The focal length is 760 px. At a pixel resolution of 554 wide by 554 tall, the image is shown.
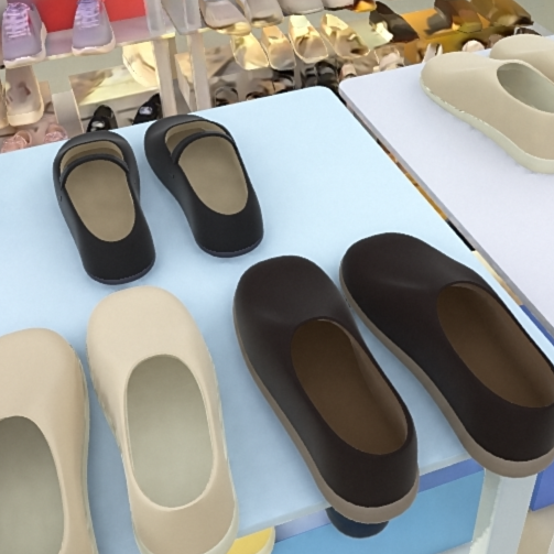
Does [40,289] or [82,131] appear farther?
[82,131]

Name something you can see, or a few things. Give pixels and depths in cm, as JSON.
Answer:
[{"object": "beige shoe", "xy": [19, 107], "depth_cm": 189.7}, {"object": "lilac sneaker", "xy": [93, 33], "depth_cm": 169.8}, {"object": "black flat shoe", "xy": [218, 218], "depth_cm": 62.7}, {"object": "dark brown loafer", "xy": [480, 387], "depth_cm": 46.2}]

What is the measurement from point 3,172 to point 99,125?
1.21 m

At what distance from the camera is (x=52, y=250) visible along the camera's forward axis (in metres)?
0.67

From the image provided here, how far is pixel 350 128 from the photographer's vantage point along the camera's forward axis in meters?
0.80

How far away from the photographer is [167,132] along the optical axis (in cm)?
73.2

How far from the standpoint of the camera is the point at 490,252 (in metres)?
0.64

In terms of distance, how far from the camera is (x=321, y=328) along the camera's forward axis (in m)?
0.57

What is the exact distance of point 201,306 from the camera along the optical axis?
610 mm

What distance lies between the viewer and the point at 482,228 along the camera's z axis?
664 millimetres

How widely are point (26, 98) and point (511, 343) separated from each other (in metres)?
1.68

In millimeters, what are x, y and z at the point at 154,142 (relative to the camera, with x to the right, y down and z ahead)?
(-118, -130, 731)

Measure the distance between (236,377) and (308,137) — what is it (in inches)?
12.95

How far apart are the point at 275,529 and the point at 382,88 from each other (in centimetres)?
48.5

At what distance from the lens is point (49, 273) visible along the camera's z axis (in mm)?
651

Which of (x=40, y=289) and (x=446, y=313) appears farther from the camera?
(x=40, y=289)

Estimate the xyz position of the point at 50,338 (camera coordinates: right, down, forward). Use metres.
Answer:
(-0.162, 0.044, 0.547)

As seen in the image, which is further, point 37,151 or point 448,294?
point 37,151
